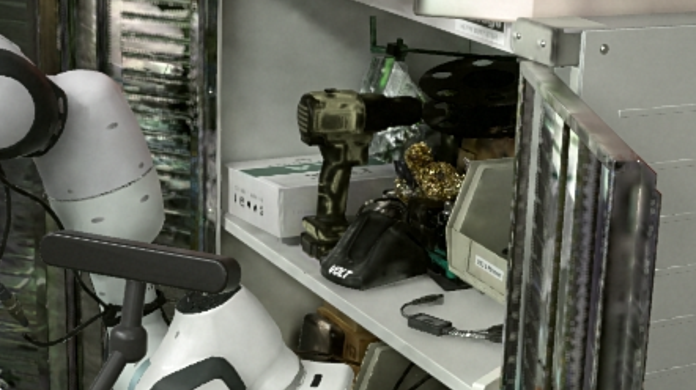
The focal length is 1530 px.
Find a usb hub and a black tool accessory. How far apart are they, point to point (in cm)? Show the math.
Usb hub: pixel (416, 320), depth ≈ 185.6 cm
Black tool accessory: pixel (351, 264), depth ≈ 200.0 cm
Offset across the image ≈ 11.0 cm
Depth offset = 200.0 - 185.6 = 14.4 cm
Total distance = √(offset across the image² + depth offset²) = √(11.0² + 14.4²) = 18.1 cm
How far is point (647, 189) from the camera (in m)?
1.091
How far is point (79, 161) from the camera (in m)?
1.476
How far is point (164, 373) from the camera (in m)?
1.598
